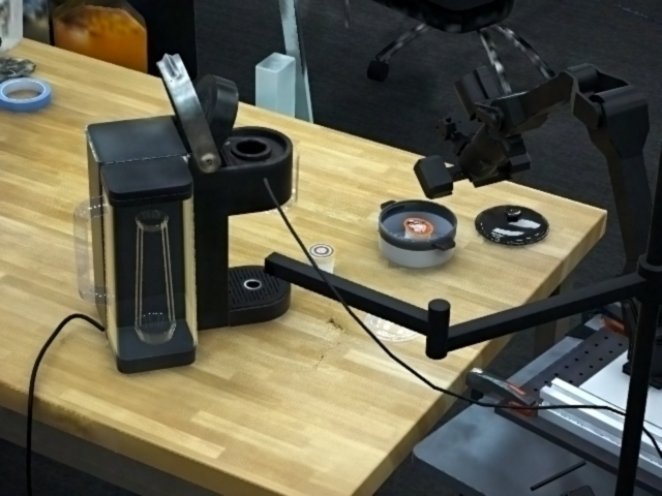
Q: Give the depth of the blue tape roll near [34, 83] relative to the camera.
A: 341 centimetres.
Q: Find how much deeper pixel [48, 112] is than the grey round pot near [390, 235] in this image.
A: 44 centimetres.
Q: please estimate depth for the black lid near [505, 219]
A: 304 centimetres.
